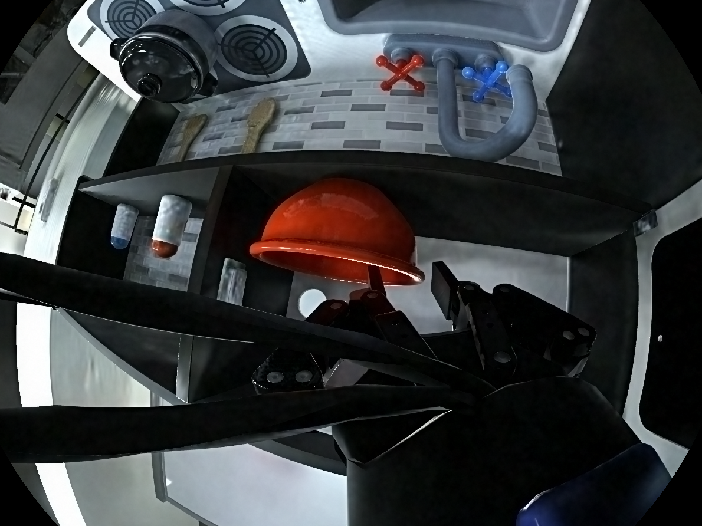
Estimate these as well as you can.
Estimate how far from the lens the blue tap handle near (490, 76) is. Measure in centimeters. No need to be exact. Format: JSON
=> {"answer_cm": 19}
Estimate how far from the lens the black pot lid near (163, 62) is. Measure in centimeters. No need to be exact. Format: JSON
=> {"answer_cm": 18}
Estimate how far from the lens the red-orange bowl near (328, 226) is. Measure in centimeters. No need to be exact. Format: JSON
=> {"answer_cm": 12}
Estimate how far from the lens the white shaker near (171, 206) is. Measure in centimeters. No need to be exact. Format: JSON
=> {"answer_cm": 22}
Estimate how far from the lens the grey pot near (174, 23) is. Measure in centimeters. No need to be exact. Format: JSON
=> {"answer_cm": 16}
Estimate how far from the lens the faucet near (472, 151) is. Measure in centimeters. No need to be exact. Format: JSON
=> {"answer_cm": 16}
